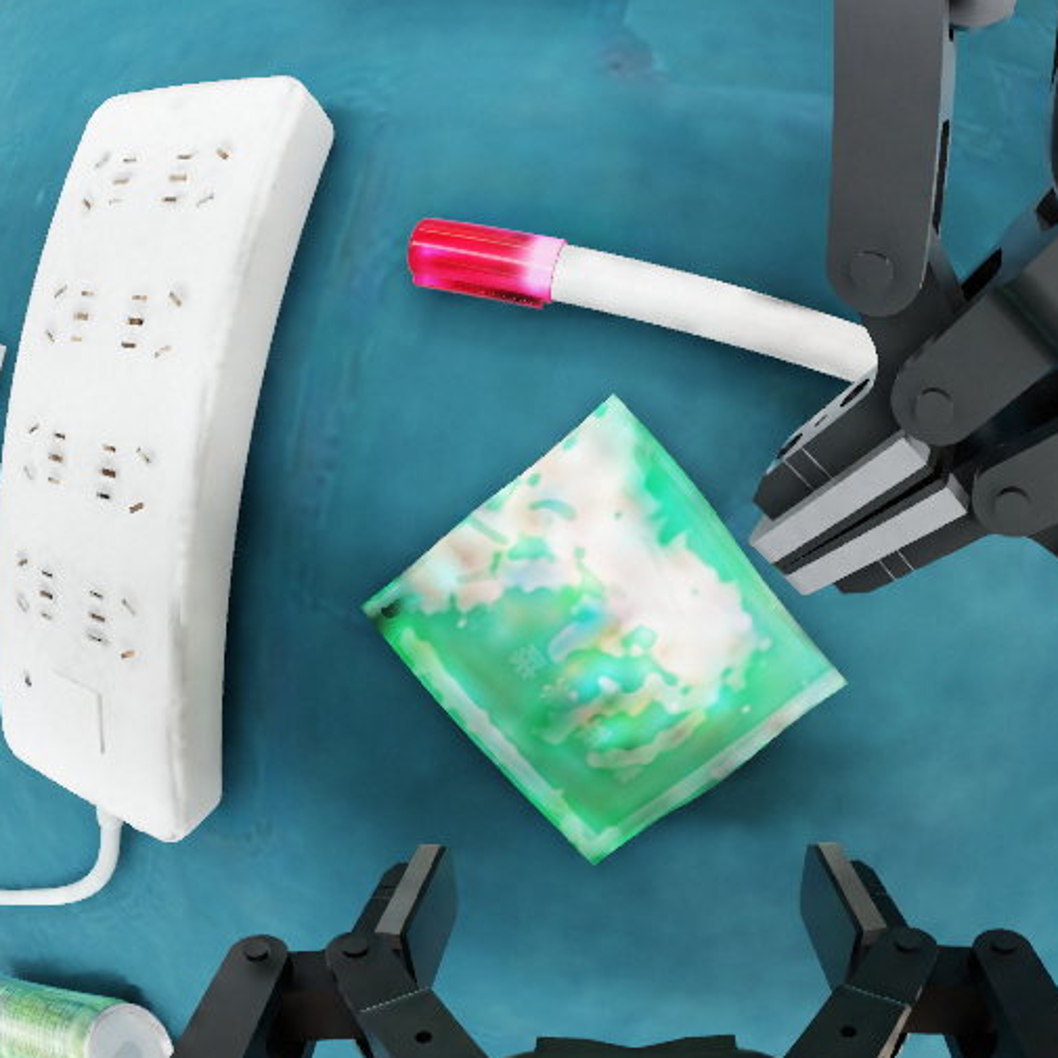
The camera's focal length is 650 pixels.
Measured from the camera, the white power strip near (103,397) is 0.135 meters away.
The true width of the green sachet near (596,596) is 0.088 meters.
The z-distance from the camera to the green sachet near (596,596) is 0.160 meters.
